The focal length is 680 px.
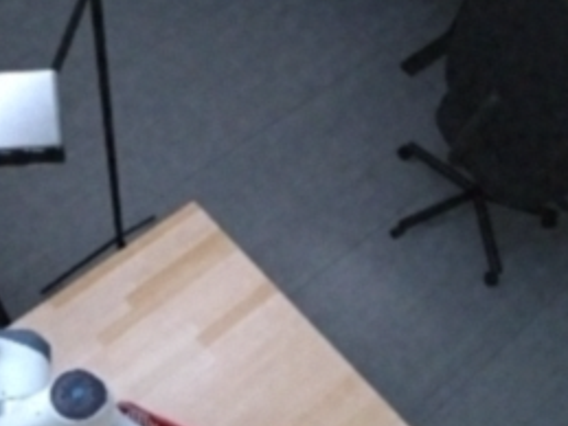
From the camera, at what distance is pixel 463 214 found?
2.67 metres

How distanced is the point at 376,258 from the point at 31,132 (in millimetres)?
1763

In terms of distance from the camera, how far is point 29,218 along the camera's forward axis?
2352 mm

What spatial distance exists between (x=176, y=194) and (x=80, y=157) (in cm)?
39.9

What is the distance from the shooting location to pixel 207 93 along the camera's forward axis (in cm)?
278.3

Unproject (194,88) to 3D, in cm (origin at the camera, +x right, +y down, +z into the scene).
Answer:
(-37.6, -49.8, 278.4)

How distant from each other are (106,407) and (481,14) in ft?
4.92

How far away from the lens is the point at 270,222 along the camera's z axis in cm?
251.1

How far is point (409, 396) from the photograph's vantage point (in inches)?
88.49

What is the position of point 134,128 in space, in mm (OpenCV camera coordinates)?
(-590, -327, 2634)

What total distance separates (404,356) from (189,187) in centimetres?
98.2

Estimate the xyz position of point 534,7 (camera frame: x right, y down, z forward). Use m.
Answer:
(0.571, -0.470, 1.714)

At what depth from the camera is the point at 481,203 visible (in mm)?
2551

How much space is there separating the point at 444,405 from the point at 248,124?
1283 millimetres

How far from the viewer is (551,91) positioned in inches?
69.73

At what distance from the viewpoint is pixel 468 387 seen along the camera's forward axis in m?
2.30

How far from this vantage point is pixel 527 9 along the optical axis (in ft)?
5.70

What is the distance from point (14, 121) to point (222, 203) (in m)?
1.64
